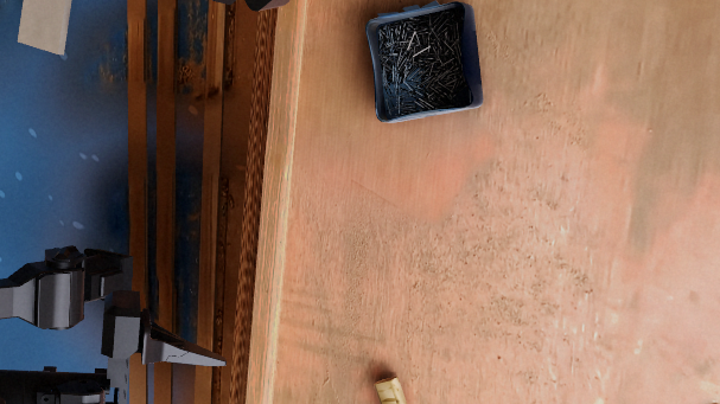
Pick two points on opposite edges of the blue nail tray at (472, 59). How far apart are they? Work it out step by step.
Physical span: about 11.1 cm
Edge pixels: (417, 4), (431, 116)
Span in pixels = sqrt((431 - 417)^2 + (116 - 4)^2) = 113 px
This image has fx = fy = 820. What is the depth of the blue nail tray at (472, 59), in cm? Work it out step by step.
Distance = focal length * physical span / span in pixels = 820 * 11.1 / 113 = 80.5 cm
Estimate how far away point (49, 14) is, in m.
1.49
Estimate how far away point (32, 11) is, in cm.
151.0
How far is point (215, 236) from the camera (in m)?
1.35
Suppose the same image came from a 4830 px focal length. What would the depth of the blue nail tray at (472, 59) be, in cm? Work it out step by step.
Distance = focal length * physical span / span in pixels = 4830 * 11.1 / 113 = 474.5 cm
